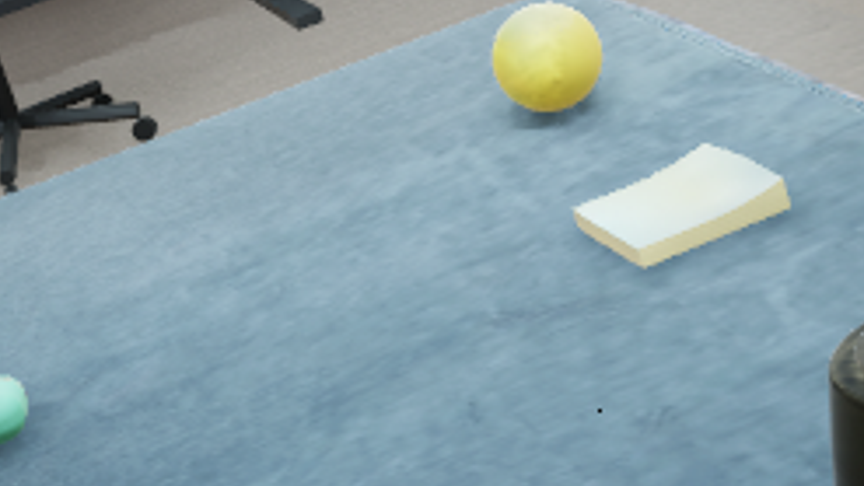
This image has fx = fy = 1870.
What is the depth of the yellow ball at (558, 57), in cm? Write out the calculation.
Actual span ≈ 6.0 cm
Opposite edges: (493, 57), (601, 57)
Span in the image = 601 − 493 = 108 px
Depth = focal length × actual span ÷ span in the image = 1870 × 6.0 ÷ 108 = 103.9 cm
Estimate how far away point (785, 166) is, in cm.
89.1
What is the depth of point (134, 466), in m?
0.81
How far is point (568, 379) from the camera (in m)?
0.76
